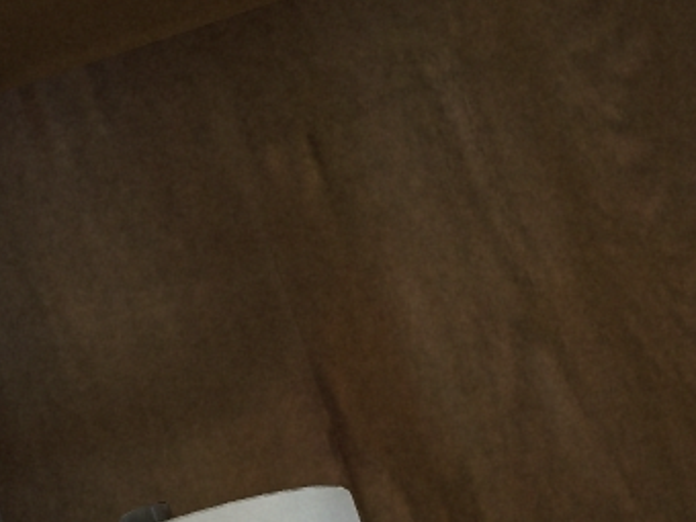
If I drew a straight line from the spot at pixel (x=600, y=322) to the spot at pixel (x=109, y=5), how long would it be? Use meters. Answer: 0.3 metres
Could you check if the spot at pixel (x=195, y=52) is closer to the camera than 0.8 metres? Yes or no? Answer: no
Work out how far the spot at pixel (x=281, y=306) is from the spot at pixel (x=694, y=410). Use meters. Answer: 0.2 metres
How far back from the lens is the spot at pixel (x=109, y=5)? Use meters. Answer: 1.4 metres
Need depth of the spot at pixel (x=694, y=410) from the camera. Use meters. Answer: 1.5 metres
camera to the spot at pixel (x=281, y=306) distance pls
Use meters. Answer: 1.5 metres
